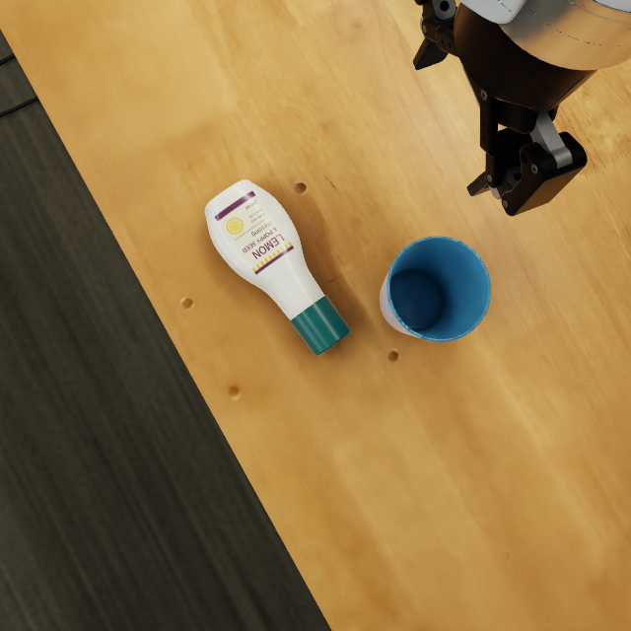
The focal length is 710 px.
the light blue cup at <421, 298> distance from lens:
23.3 inches
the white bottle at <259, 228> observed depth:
21.7 inches
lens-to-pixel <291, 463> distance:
22.5 inches
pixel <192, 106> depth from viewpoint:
23.2 inches
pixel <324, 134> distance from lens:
23.6 inches
